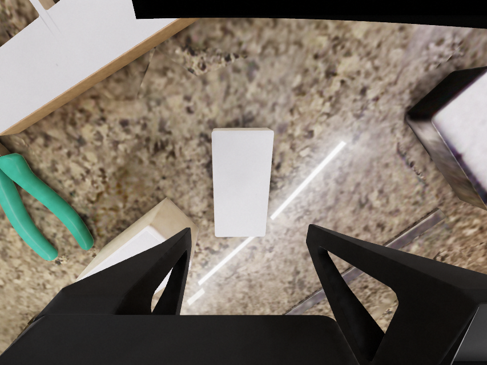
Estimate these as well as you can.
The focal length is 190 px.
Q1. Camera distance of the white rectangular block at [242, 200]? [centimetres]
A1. The white rectangular block at [242, 200] sits about 17.2 centimetres away.

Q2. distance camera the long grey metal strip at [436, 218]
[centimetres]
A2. 19.8 centimetres or so.

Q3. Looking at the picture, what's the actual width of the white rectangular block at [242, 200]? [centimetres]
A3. About 4.9 centimetres across.

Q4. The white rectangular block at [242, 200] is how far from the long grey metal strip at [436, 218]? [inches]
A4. approx 8.1 inches

